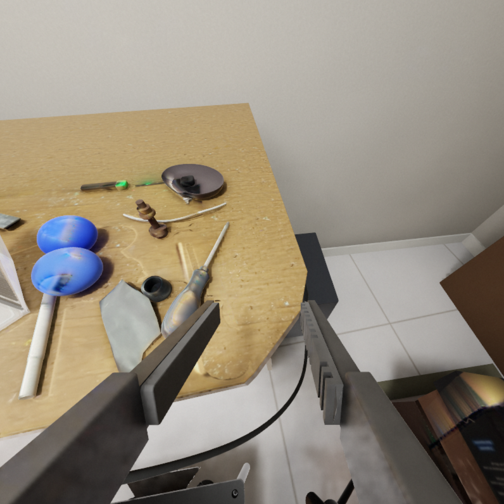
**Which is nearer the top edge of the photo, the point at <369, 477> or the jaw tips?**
The jaw tips.

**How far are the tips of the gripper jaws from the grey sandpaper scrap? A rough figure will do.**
13 cm.

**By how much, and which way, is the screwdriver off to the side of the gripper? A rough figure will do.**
7 cm to the left.

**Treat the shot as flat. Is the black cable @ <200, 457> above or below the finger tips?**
Below.

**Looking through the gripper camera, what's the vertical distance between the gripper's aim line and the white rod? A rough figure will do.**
6 cm down.

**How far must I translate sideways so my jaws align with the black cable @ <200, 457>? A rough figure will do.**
8 cm to the left.

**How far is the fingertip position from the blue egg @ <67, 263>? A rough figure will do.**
18 cm.

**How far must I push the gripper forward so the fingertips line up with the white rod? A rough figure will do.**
4 cm.

